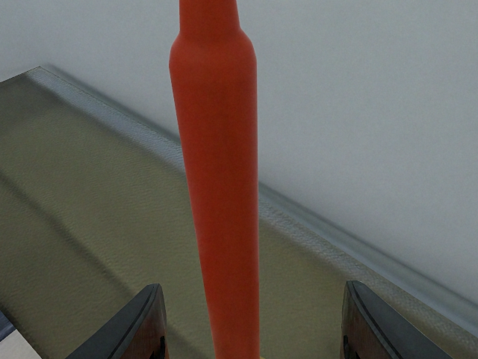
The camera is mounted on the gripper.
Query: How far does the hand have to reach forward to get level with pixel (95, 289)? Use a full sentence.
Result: The along-axis distance from the fingertips to pixel (95, 289) works out to 12.3 centimeters.
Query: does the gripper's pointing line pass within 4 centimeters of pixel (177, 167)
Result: No
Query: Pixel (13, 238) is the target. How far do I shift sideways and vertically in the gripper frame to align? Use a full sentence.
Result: The alignment correction needed for pixel (13, 238) in the gripper frame is 16.4 centimeters to the left and 10.0 centimeters down.
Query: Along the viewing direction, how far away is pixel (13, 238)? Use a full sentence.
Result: Measured from the camera, pixel (13, 238) is 29.3 centimeters away.
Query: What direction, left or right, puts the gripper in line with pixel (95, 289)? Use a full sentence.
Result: Aligning the TCP with pixel (95, 289) requires a shift to the left.
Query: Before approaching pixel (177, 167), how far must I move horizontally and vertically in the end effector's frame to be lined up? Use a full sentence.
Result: To line the gripper up with pixel (177, 167) in its own frame, it should move 5.6 centimeters to the left and 7.7 centimeters down.
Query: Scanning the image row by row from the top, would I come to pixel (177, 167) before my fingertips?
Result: Yes.
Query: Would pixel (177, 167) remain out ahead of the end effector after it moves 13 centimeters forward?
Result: Yes
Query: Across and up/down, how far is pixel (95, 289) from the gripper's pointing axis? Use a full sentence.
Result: The alignment correction needed for pixel (95, 289) in gripper coordinates is 9.4 centimeters to the left and 10.9 centimeters down.
